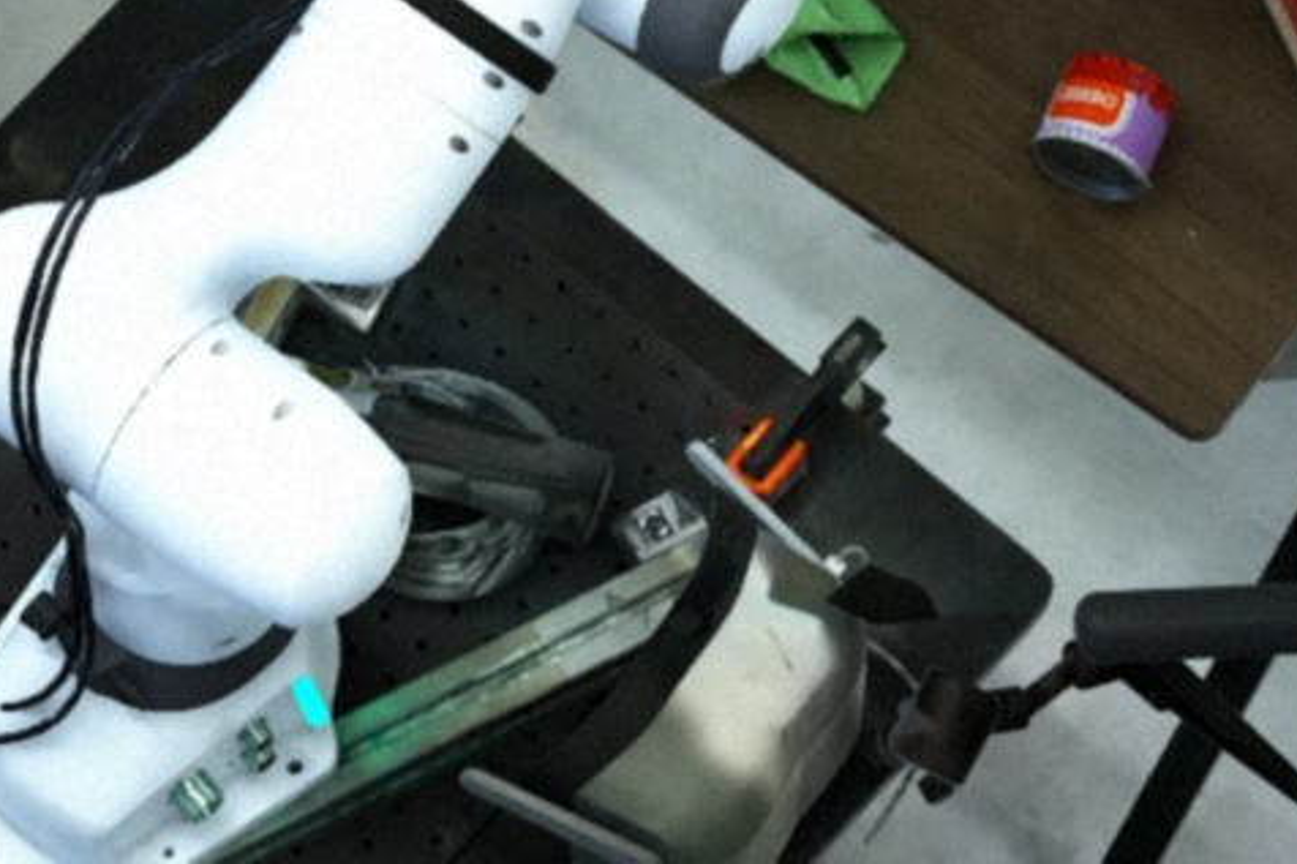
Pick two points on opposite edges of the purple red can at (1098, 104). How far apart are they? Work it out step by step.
True size ≈ 6.3 cm
Edge pixels: (1057, 87), (1165, 131)
Apparent size = √((1165 − 1057)² + (131 − 87)²) = 117 px
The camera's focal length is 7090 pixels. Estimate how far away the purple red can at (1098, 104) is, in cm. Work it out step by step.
Distance = focal length × true size ÷ apparent size = 7090 × 6.3 ÷ 117 = 381.8 cm
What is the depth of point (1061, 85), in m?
3.82
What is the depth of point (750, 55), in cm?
335.1
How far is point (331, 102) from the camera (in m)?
3.26
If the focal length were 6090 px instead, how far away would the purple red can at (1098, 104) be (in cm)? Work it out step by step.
Distance = focal length × true size ÷ apparent size = 6090 × 6.3 ÷ 117 = 327.9 cm
